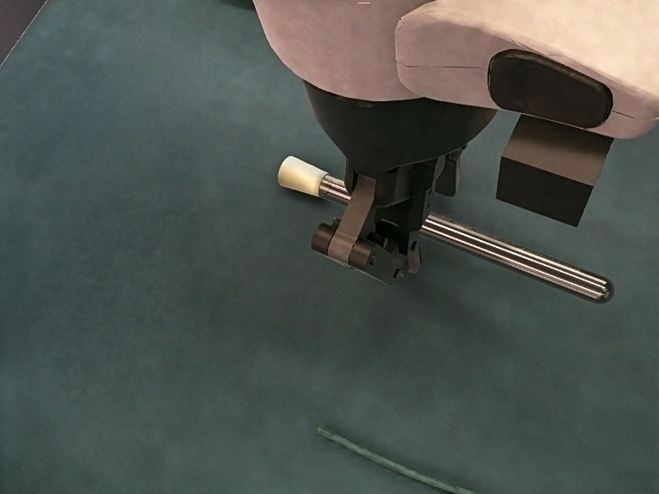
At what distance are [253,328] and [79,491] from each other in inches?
4.99

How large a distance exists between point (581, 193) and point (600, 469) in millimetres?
191

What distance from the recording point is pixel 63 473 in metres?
0.359

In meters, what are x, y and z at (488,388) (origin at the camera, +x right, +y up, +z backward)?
(0.081, -0.072, -0.336)

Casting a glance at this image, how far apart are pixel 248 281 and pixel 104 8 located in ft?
0.874

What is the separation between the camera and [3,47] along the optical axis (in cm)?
67.6

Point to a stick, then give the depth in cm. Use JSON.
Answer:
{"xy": [529, 259], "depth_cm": 34.3}

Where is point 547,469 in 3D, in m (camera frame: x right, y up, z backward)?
(0.105, -0.107, -0.315)

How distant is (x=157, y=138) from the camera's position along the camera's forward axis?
1.450 feet

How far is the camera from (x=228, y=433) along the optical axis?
0.351 meters

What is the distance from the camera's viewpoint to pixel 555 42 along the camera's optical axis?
154 millimetres

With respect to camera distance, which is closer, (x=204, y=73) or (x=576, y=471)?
(x=576, y=471)

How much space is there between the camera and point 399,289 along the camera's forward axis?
1.202ft

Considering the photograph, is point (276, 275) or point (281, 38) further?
point (276, 275)

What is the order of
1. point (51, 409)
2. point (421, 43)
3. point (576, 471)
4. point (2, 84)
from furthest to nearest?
point (2, 84) > point (51, 409) > point (576, 471) > point (421, 43)

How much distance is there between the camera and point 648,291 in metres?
0.340

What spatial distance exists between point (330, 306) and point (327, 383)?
4.4 centimetres

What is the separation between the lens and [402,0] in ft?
0.505
